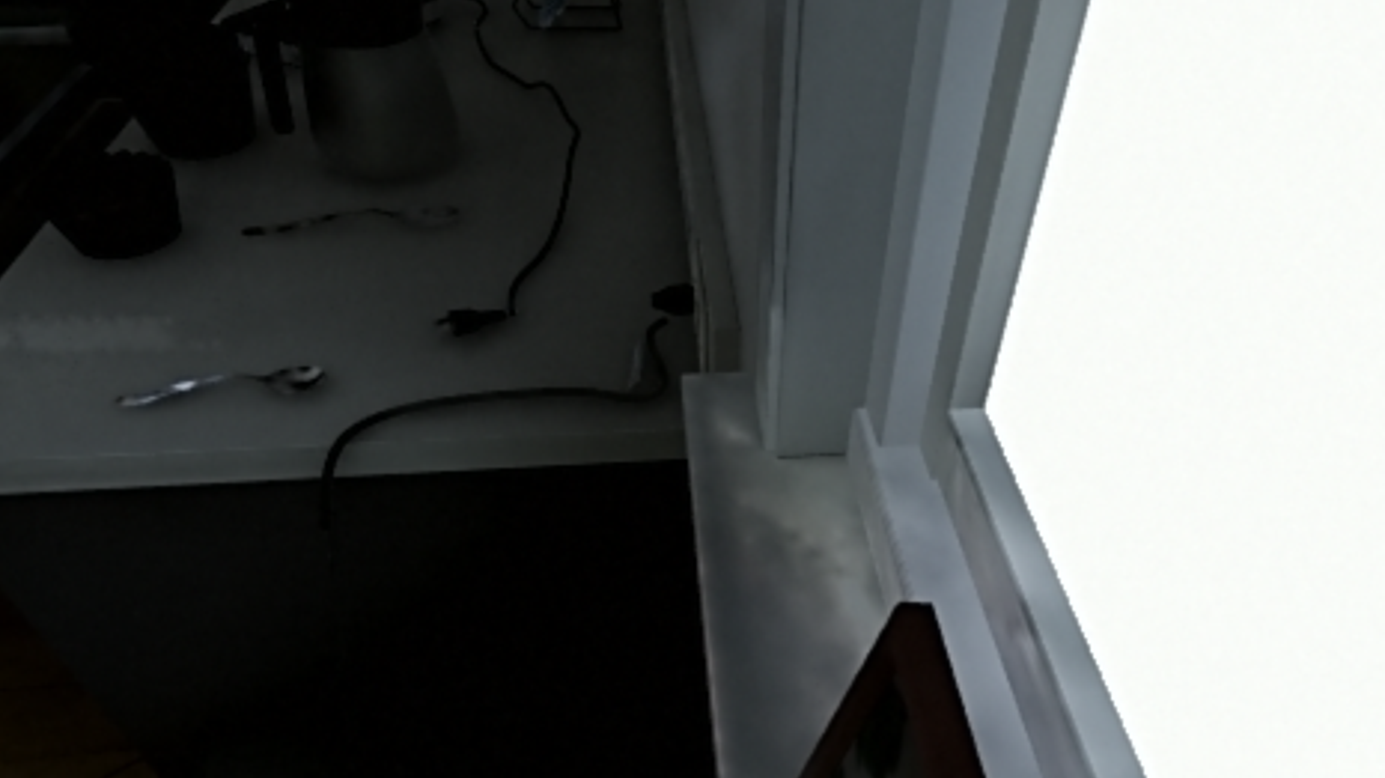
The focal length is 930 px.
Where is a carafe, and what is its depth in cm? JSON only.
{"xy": [373, 84], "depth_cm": 97.4}
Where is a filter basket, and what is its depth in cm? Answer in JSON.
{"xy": [209, 93], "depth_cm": 100.2}
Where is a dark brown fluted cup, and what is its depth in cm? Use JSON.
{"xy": [120, 192], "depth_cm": 94.4}
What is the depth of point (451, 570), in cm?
88.2
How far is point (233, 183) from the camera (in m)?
1.014
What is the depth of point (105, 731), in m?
1.509
